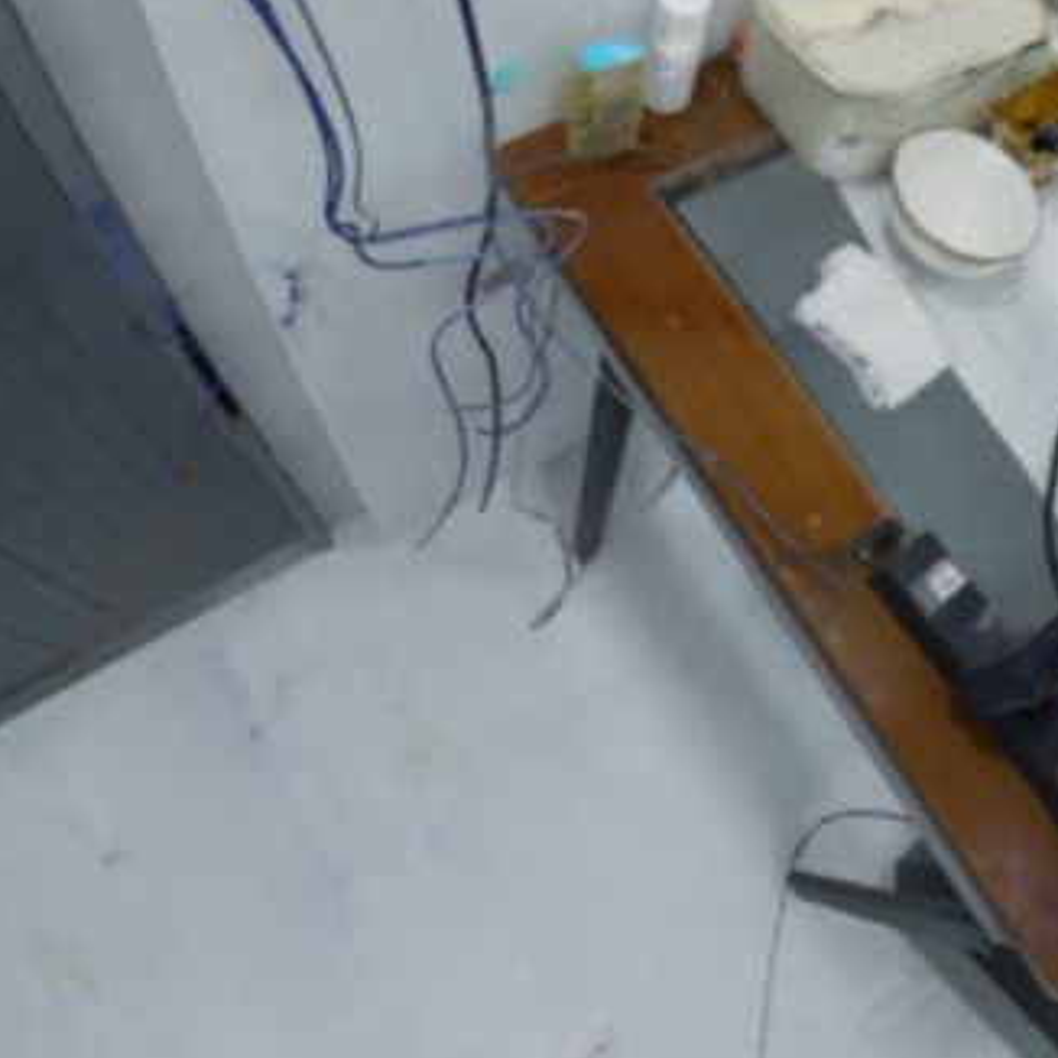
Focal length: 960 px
What is the true 3D distance from the folded white napkin at pixel (884, 355) to the white bottle at pixel (673, 73)?
Roughly 24.4 centimeters
Length of the folded white napkin at pixel (884, 355) (longest side)?
Roughly 11.0 centimeters
